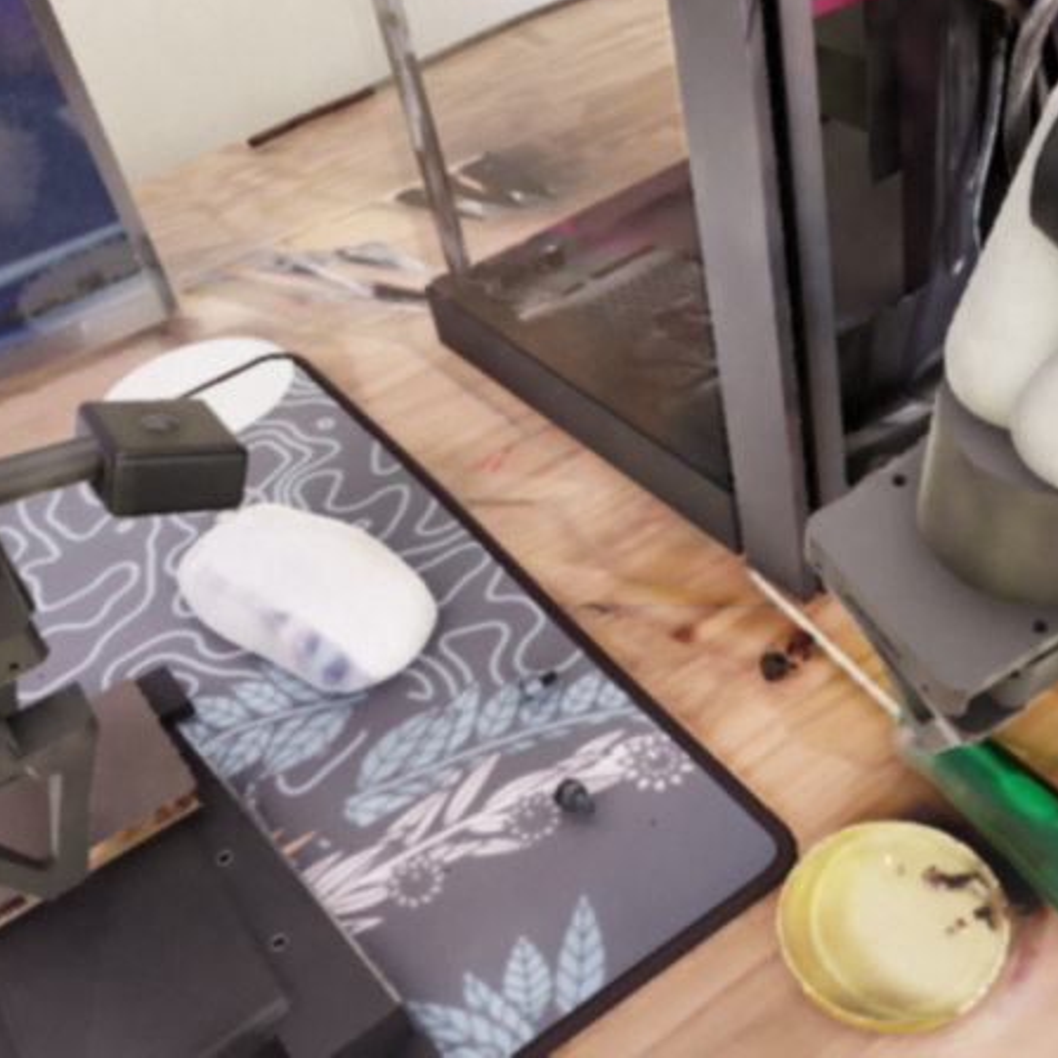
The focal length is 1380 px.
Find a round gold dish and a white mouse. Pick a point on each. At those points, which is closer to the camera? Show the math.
Round gold dish: pixel (884, 967), depth ≈ 41.4 cm
White mouse: pixel (258, 563), depth ≈ 53.1 cm
Depths: 41.4 < 53.1
Closer: round gold dish
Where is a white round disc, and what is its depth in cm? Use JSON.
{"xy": [152, 376], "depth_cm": 71.2}
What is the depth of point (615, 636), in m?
0.536
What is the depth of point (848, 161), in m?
0.755
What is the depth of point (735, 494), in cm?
54.2
